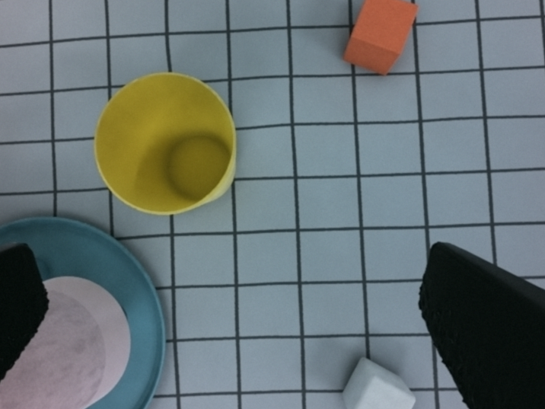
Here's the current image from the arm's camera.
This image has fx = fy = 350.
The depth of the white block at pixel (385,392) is 22.3 centimetres.
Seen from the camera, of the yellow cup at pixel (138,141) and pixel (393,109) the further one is pixel (393,109).
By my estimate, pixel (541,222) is 25.8 centimetres from the camera.
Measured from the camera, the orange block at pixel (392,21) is 23.4 centimetres away.
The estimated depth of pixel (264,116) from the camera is 26.8 centimetres.
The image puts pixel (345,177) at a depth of 26.4 centimetres.
